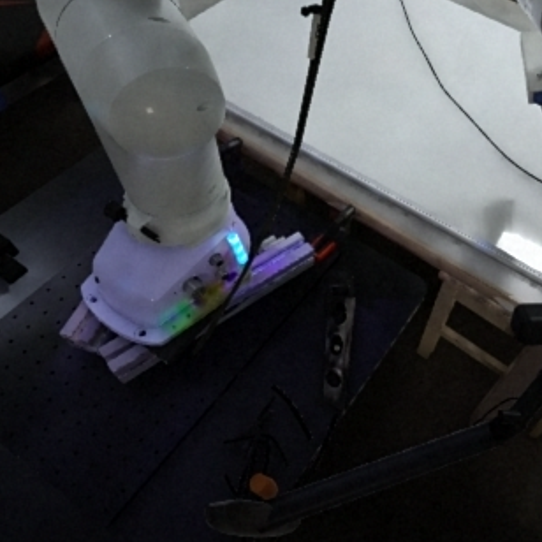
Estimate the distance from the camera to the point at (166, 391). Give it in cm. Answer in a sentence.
Along the camera's viewing axis, the point at (166, 391) is 74.9 cm out.
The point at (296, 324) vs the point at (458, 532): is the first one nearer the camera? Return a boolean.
true
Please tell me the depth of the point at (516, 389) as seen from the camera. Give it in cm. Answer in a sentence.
In this image, the depth of the point at (516, 389) is roughly 107.1 cm.
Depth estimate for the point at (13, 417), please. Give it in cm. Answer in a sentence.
The distance from the camera to the point at (13, 417) is 75.6 cm.
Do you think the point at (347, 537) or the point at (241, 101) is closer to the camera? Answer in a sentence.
Weighing the point at (347, 537) against the point at (241, 101) for camera distance, the nearer is the point at (241, 101).
